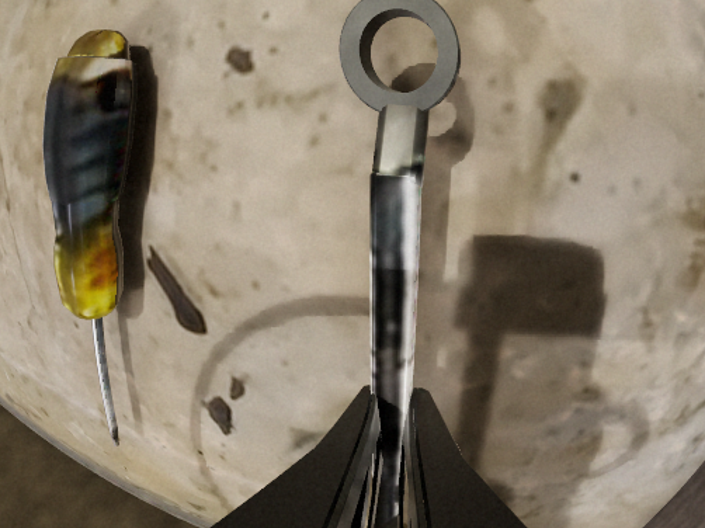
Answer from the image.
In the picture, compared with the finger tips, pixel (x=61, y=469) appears lower.
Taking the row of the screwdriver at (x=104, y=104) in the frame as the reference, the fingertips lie below it.
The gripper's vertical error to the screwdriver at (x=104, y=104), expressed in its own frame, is 85mm up.
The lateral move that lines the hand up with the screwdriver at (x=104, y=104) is 93mm to the left.
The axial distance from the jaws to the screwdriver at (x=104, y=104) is 28mm.
